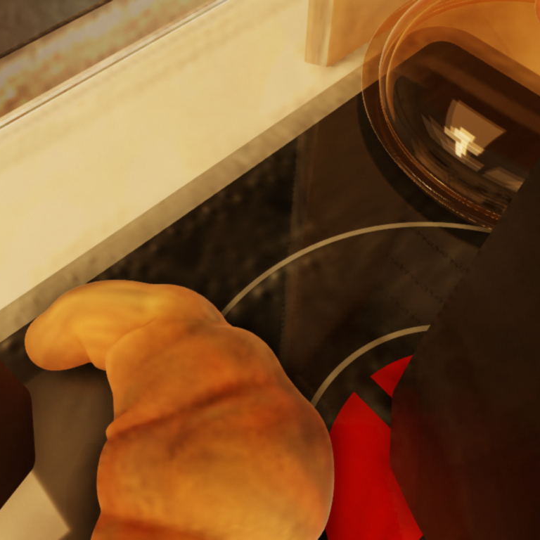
[request] From the tips of the fingers, how far is it to the surface at (418,226), in m? Round it. Reply in plain English.
[reply] About 0.06m from the surface at (418,226).
[request] how far left right up down to get on the surface at (338,52)
(Unit: m) Round it. Reply in plain English.
[reply] Shift 0.03m to the right and 0.07m up.
[request] Should you shift left or right to be lined up with the surface at (323,266)? Reply in plain English.
[reply] Right, judging by the image.
[request] For the tool to point directly at the surface at (323,266), does it move up or down in the camera picture? Reply in plain English.
[reply] Shift up.
[request] Approach-axis distance from fingertips to the surface at (338,52), please. (Unit: m) Round it. Reply in plain English.
[reply] Still 0.07m.
